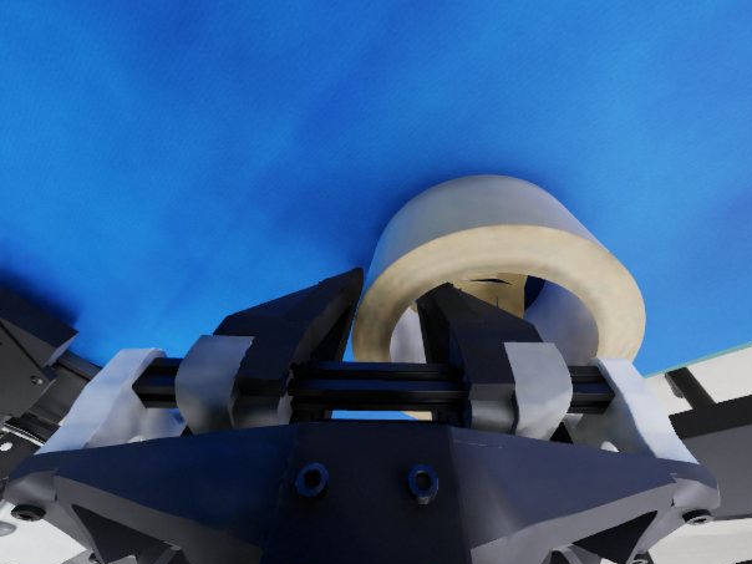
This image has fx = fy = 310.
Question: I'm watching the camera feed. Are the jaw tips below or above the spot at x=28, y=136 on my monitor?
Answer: below

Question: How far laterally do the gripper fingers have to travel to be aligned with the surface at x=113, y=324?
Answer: 0.198m to the left

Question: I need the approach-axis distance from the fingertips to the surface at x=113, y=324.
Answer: 0.027m

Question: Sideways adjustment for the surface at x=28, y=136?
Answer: 0.171m to the left

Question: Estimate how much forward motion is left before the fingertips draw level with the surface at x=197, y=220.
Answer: 0.016m

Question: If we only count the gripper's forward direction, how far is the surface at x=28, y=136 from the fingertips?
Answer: 0.024m

